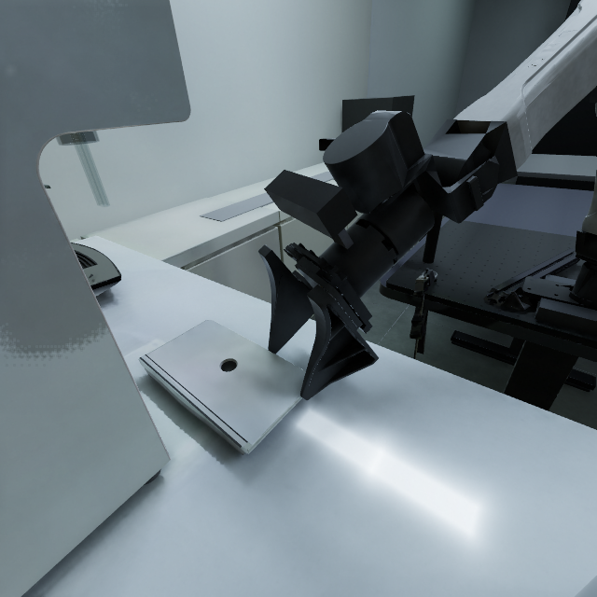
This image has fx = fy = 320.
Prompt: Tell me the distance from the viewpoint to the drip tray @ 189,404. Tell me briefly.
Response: About 30.2 cm.

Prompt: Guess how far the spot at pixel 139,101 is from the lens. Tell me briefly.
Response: About 16.6 cm.

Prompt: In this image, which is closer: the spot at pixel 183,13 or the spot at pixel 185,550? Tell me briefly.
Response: the spot at pixel 185,550

